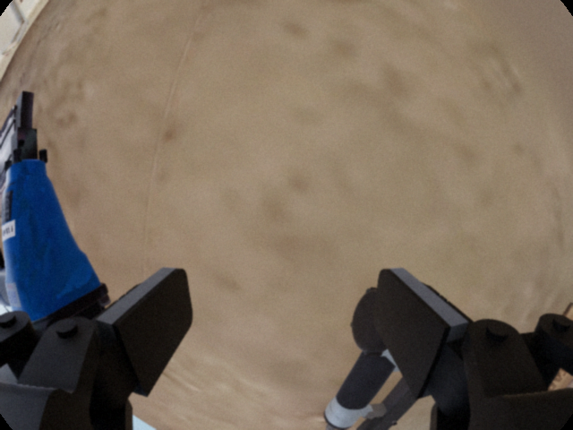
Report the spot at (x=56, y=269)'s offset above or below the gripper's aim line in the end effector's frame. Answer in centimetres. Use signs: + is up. -2.2
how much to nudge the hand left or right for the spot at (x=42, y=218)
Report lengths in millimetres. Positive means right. -191
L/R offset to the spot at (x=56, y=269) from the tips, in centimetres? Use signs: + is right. -17.6
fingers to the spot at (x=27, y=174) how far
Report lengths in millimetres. 222
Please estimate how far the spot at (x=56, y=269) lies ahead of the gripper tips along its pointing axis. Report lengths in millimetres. 46
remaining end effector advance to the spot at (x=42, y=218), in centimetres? 5.0
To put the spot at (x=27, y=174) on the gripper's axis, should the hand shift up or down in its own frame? up
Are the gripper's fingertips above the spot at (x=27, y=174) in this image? no
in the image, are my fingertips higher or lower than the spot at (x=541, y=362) higher
